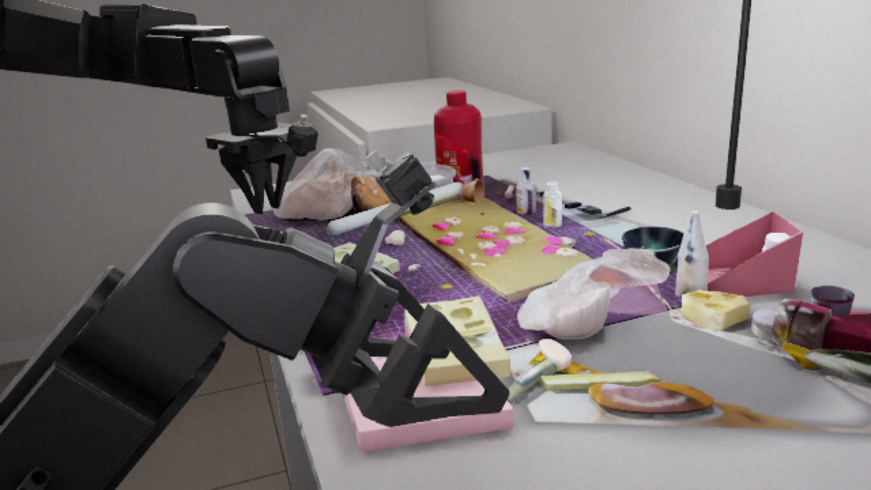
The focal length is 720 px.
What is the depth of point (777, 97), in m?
1.047
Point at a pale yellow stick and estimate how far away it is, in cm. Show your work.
Position in the image: (614, 379)
Edges: (540, 383), (657, 378)
Span in pixels = √((657 − 540)² + (383 − 378)²) = 117 px
True span ≈ 10.4 cm
Depth = focal length × true span ÷ span in pixels = 720 × 10.4 ÷ 117 = 64.0 cm
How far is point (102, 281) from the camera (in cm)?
38.0
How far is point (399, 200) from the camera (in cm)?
42.4
